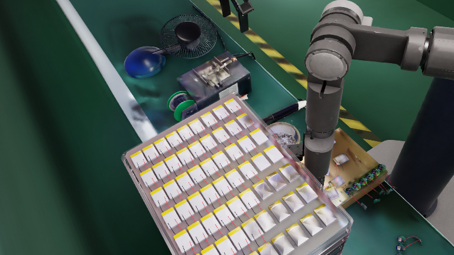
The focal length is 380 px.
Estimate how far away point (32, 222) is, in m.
0.87
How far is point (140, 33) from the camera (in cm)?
123.1
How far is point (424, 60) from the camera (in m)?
0.45
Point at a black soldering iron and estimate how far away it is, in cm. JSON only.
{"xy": [296, 107], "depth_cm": 95.8}
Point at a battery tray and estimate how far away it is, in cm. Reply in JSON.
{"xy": [305, 247], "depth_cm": 50.5}
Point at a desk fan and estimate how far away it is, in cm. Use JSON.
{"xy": [151, 64], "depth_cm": 109.8}
